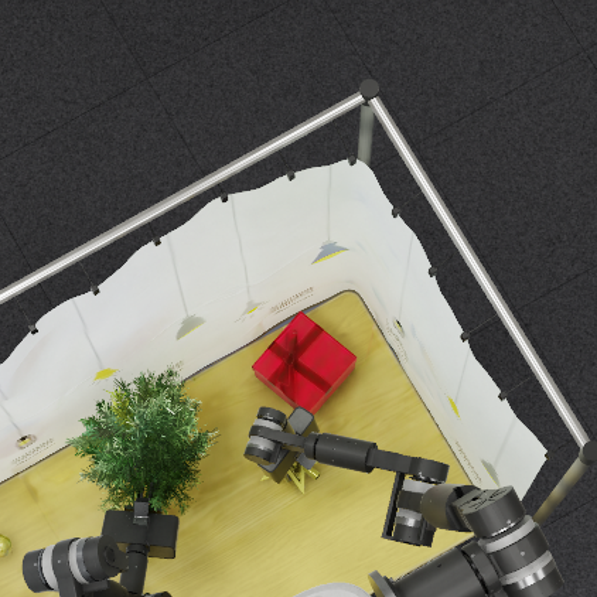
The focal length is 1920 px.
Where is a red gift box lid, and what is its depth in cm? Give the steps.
Pixel: (311, 368)
Opposite edges: (279, 391), (329, 334)
Span in the image = sqrt((329 - 279)**2 + (391 - 334)**2) = 76 px
Real span ~ 15.6 cm
Depth = focal length * real span / span in the image = 1920 * 15.6 / 76 = 394.1 cm
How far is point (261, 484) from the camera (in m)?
3.990
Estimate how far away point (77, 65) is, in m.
4.961
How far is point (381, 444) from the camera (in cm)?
399.3
